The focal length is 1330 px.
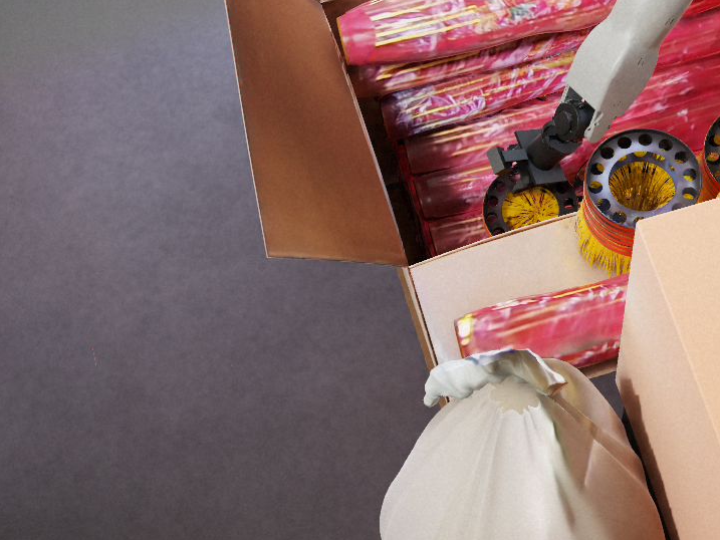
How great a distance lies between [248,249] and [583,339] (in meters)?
1.199

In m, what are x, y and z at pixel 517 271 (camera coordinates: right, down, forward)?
(0.245, 0.002, 2.075)

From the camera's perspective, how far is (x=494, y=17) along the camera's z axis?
219.7 cm

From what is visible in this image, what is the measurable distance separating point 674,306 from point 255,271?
5.398 ft

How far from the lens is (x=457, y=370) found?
1.728 m

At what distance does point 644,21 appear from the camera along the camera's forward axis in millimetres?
2038

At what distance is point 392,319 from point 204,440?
0.474 m

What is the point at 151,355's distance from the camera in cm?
290.6

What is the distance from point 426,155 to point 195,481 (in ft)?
2.897

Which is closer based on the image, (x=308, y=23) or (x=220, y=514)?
(x=308, y=23)

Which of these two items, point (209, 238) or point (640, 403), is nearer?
point (640, 403)

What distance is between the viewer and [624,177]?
6.718ft

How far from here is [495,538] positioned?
1.696 meters

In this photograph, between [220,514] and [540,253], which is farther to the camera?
[220,514]

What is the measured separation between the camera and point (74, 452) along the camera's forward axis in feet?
9.312

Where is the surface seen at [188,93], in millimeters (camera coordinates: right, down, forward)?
(-409, -419, 3170)

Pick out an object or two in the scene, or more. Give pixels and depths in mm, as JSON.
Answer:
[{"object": "black holed ring", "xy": [491, 227], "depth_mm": 2313}]

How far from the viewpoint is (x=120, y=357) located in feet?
9.560
